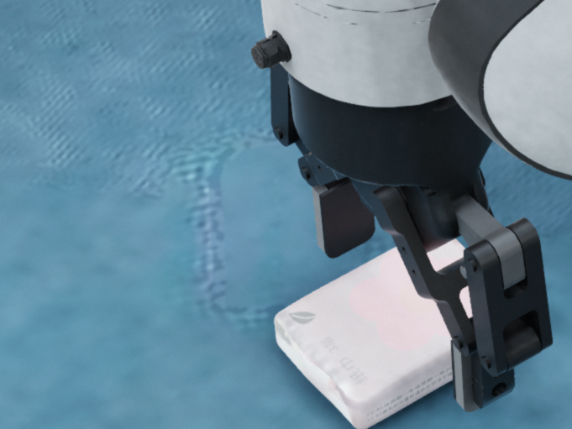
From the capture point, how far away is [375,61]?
1169 mm

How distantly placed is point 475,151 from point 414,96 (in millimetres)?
53

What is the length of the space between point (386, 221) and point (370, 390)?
8.4cm

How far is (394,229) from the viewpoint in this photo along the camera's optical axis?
1.253 meters

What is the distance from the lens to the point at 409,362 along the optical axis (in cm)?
131.7

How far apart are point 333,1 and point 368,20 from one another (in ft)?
0.043

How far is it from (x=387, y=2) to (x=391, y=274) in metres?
0.217

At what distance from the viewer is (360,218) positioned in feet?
4.437

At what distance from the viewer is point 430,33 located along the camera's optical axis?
1.066m

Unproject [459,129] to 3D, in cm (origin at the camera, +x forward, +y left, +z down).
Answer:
(121.2, -5.9, -2.9)

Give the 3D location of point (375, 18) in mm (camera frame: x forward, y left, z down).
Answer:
(1154, -29, -63)

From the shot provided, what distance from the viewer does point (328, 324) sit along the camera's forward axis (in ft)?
4.368

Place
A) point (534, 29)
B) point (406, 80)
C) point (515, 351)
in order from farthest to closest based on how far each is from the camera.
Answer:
point (515, 351)
point (406, 80)
point (534, 29)

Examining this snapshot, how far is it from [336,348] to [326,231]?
49mm

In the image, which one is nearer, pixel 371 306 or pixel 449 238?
pixel 449 238

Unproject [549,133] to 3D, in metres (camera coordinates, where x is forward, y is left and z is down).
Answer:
(1.047, -0.077, -0.024)

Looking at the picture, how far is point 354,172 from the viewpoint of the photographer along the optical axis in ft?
4.017

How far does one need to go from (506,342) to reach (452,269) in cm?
3.4

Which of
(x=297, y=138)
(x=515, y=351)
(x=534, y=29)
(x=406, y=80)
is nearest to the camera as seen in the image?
(x=534, y=29)

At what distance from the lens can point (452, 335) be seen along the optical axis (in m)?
1.273

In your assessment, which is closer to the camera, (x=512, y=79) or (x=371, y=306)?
(x=512, y=79)

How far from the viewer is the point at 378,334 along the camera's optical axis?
1.327 m

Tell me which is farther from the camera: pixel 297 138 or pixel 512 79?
pixel 297 138
